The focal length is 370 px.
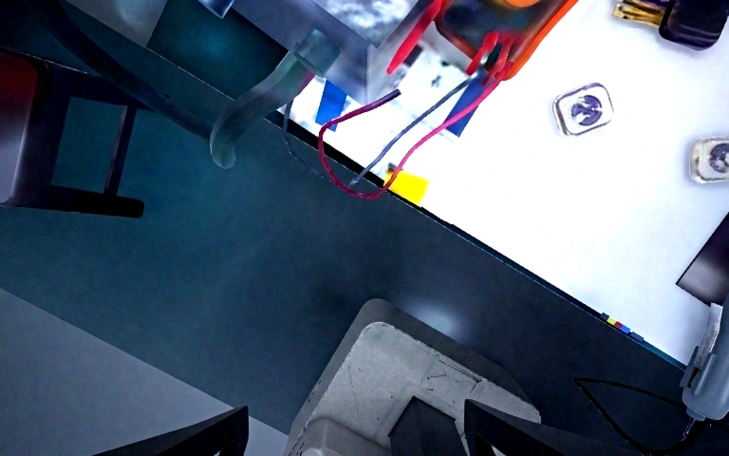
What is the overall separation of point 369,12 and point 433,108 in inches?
5.23

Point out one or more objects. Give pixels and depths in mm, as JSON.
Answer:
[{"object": "black cable", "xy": [691, 438], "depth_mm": 346}, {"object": "white case", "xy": [588, 109], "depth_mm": 315}]

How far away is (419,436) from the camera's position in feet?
2.50

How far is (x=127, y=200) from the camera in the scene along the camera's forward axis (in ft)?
3.33

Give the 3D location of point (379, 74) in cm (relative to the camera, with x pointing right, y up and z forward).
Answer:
(1.1, 11.2, 27.0)

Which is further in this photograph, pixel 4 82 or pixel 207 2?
pixel 4 82

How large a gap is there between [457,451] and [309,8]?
0.84 meters

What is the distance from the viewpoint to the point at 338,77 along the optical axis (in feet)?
0.94

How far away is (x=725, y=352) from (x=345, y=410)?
29.80 inches

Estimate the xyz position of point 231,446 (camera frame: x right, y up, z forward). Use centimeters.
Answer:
(-5.0, -8.2, 13.8)

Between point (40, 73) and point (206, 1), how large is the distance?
26.38 inches

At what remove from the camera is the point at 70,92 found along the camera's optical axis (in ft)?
2.48

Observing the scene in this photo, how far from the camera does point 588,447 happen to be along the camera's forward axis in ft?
0.29

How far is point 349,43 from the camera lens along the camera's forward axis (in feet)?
0.67

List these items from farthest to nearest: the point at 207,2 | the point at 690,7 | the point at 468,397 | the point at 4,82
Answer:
the point at 468,397
the point at 4,82
the point at 690,7
the point at 207,2

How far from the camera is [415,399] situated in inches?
34.97

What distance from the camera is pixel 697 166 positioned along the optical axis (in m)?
0.32

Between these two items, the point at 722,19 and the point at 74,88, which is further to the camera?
the point at 74,88
